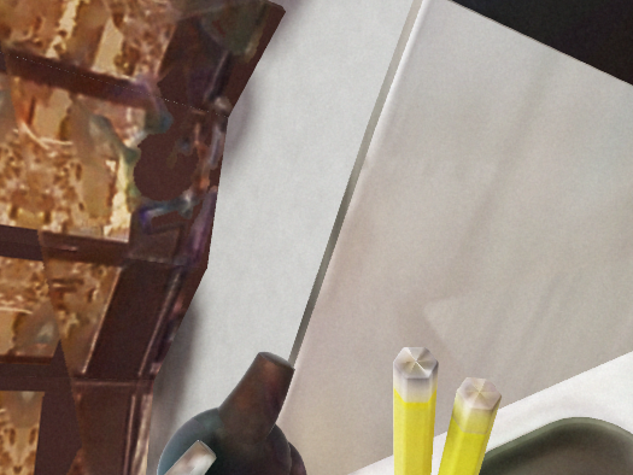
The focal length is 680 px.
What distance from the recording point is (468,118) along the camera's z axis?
1.231 feet

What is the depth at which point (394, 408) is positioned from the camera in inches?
4.72

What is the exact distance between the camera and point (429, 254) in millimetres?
384

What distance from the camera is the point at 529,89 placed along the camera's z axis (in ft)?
1.131

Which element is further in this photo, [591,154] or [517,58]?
[517,58]

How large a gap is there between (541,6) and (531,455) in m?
0.127

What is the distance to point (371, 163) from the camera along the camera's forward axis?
0.437 metres

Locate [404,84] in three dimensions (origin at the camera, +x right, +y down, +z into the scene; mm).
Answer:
(55, -95, 423)

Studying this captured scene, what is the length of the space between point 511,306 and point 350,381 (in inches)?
5.05

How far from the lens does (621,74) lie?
0.430 ft

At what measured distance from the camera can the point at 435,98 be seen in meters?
0.398

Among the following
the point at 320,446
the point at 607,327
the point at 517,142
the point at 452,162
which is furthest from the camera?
the point at 320,446

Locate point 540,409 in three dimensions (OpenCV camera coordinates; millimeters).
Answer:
(63, 48, 193)

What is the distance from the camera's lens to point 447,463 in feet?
0.406

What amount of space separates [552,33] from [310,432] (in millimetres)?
368

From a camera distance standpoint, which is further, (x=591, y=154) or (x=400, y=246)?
(x=400, y=246)
